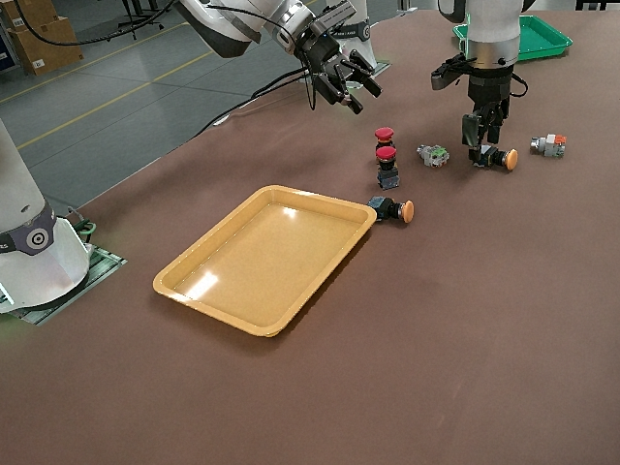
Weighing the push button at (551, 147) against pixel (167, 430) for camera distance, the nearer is pixel (167, 430).
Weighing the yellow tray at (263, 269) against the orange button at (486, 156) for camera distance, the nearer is the yellow tray.
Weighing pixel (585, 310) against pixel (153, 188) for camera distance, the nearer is pixel (585, 310).
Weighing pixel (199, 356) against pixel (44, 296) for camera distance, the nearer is pixel (199, 356).
